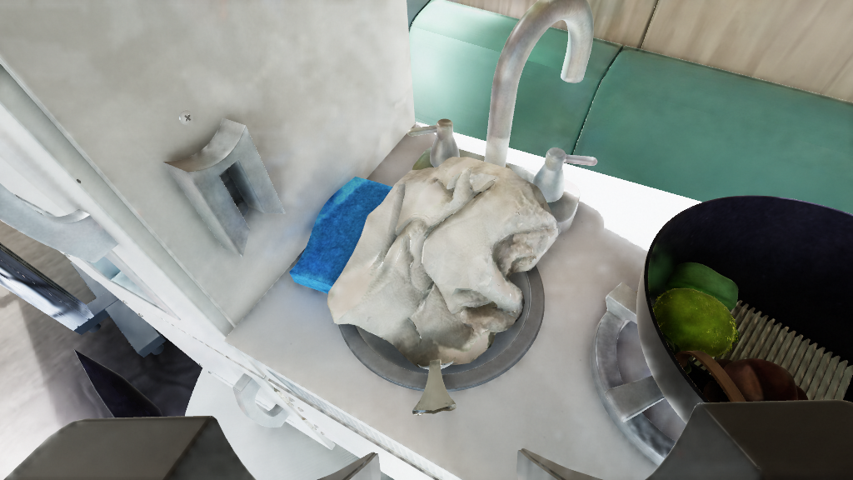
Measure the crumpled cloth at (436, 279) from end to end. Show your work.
Real size ≈ 16.1 cm
Edges: (399, 352), (496, 165)
Apparent size = sqrt((496 - 399)^2 + (352 - 165)^2) = 211 px
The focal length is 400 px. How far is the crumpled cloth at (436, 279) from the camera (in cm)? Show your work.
Distance from the camera = focal length * real size / apparent size = 400 * 16.1 / 211 = 30.5 cm
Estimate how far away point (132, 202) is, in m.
0.21
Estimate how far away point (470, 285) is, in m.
0.30
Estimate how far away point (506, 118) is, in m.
0.32
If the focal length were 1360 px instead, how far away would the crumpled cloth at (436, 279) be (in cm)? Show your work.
Distance from the camera = focal length * real size / apparent size = 1360 * 16.1 / 211 = 103.8 cm
